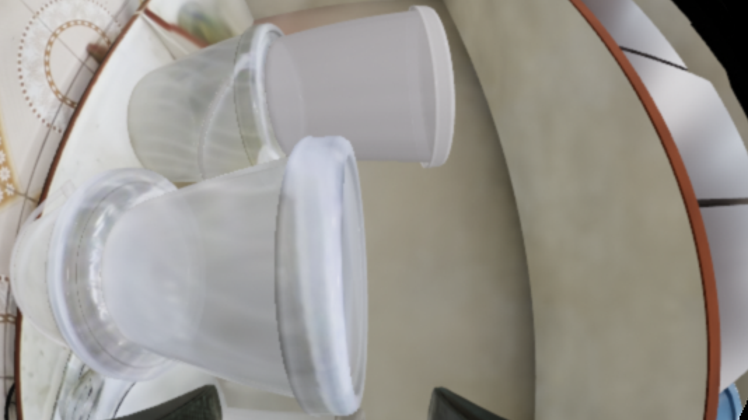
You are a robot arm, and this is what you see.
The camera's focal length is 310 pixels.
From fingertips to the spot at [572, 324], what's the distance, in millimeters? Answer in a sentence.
The gap between the jaw tips and the spot at [572, 324] is about 388 mm.

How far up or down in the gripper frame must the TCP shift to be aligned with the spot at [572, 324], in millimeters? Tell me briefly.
The gripper should go 104 mm down.

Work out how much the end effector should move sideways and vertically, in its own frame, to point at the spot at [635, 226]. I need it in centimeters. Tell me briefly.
Move the gripper 28.7 cm right and 3.7 cm up.

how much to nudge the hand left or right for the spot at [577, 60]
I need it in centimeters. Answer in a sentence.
I need to move sideways to line up with the spot at [577, 60], and the move is 28.4 cm right.

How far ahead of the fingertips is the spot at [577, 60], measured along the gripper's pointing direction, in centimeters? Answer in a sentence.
Moving straight along its axis, the tool tip reaches the level of the spot at [577, 60] after 19.5 cm.

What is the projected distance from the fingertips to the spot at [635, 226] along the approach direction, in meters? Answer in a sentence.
The along-axis distance from the fingertips to the spot at [635, 226] works out to 0.118 m.

